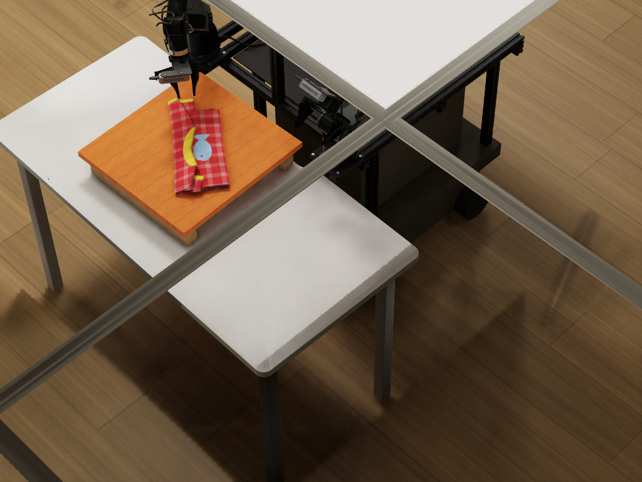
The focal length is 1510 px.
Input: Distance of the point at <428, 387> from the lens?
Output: 4.90 meters
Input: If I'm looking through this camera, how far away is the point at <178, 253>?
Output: 4.30 meters
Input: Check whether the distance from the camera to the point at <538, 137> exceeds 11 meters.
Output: no
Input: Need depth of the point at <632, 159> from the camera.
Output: 5.52 meters
